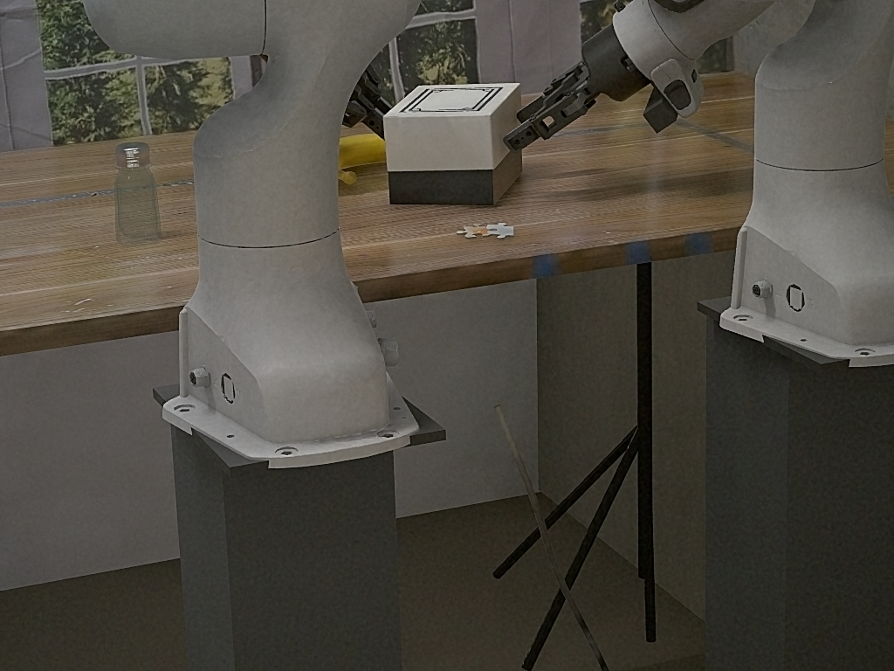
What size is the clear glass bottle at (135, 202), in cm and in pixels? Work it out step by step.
Actual size ≈ 8.0 cm
Endpoints: (132, 167), (140, 246)
Size in the image = √((140 − 132)² + (246 − 167)²) = 79 px
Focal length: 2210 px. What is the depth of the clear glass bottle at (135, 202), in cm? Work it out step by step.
Distance = focal length × actual size / size in the image = 2210 × 8.0 / 79 = 223.8 cm
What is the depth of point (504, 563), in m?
3.527
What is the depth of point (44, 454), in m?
3.542
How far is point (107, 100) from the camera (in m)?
2.712
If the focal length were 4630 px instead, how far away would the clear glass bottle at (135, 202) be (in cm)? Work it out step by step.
Distance = focal length × actual size / size in the image = 4630 × 8.0 / 79 = 468.9 cm
